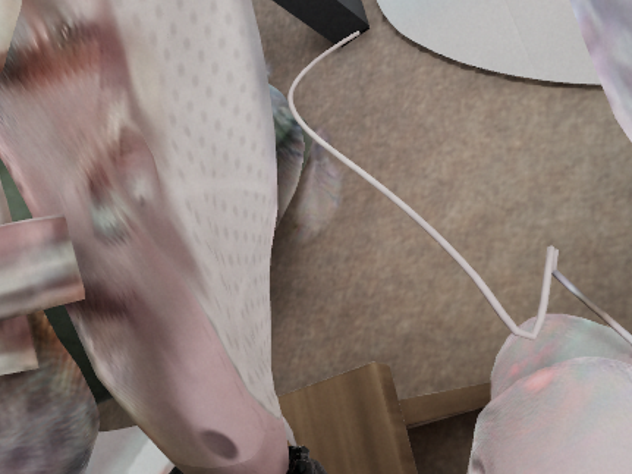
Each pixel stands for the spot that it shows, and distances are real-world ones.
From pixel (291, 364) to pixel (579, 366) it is 59.3 cm.
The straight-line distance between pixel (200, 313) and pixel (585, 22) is 12.7 cm.
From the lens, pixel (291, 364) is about 75.3 cm away.
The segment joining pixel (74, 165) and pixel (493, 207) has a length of 62.5 cm.
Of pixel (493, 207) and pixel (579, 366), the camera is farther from pixel (493, 207).
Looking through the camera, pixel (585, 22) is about 16.1 cm away.
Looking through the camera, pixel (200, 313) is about 6.9 cm away.
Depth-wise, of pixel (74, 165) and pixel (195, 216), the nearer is pixel (74, 165).
